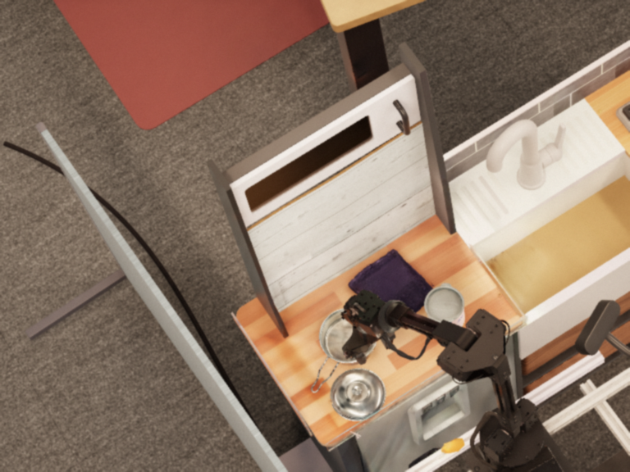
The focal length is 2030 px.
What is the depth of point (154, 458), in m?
3.859
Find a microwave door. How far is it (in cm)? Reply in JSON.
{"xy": [296, 163], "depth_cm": 299.5}
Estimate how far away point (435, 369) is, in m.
3.309
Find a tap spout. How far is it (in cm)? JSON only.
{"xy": [526, 125], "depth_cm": 323.0}
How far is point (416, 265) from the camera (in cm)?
338.7
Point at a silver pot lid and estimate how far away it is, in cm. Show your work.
Position in the image: (357, 397)
Edges: (334, 408), (381, 379)
Size in pixels = √((381 − 334)² + (408 − 379)²) = 55 px
True size ≈ 9.1 cm
Distance = focal length × true size ÷ size in pixels = 2030 × 9.1 ÷ 55 = 335.9 cm
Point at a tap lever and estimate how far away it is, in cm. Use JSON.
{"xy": [556, 156], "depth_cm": 338.2}
